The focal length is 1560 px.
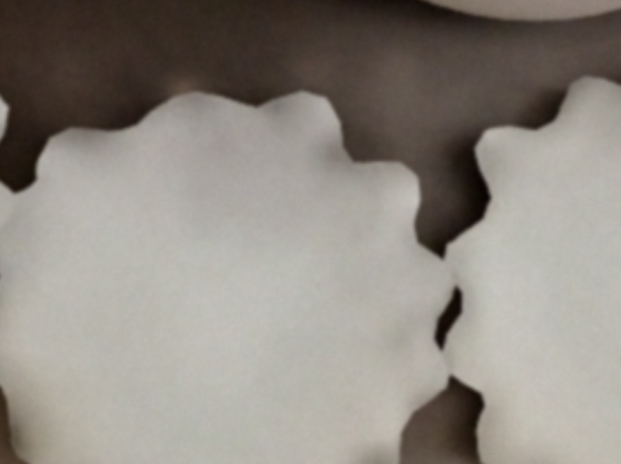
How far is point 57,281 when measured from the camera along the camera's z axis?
4.01 inches

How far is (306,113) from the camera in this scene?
10.2cm

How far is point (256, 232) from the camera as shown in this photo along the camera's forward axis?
103 mm

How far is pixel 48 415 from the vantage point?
101mm

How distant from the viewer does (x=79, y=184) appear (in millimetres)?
102

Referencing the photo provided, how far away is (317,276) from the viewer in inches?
4.05

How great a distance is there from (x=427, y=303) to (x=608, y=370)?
13mm

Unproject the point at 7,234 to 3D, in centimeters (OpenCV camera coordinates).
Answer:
(-2.0, 0.0, 10.2)

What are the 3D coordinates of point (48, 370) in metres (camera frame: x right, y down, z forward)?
(-0.017, 0.009, 0.101)

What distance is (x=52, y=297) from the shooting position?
0.102m

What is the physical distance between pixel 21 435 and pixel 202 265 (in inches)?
0.64

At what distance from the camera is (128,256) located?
0.102 metres

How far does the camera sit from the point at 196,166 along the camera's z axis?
10.2 centimetres

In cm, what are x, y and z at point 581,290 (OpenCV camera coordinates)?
(1.8, 0.4, 10.3)
